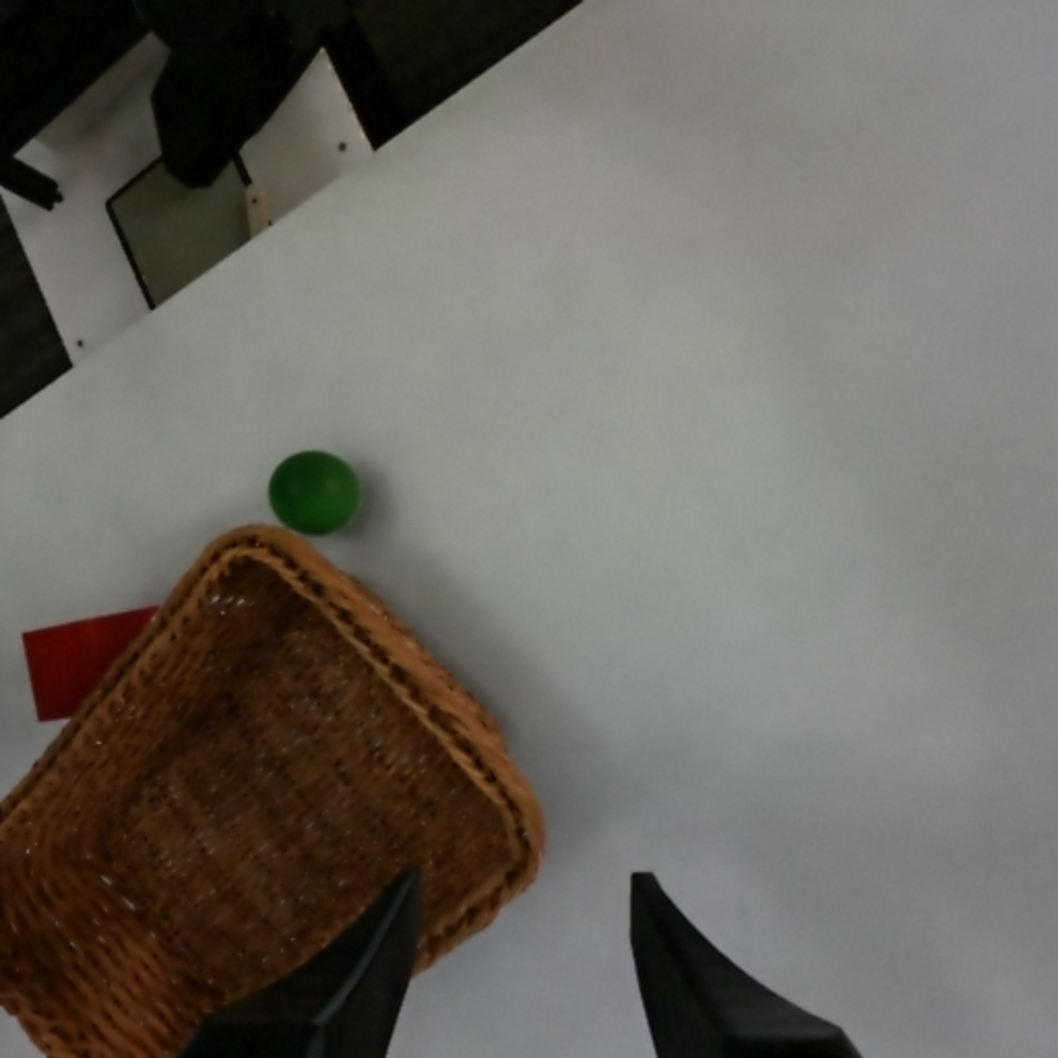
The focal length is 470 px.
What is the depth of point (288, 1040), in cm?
7.4
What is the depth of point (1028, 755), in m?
0.201
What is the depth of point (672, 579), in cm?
22.9
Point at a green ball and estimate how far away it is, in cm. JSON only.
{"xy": [315, 490], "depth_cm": 22.3}
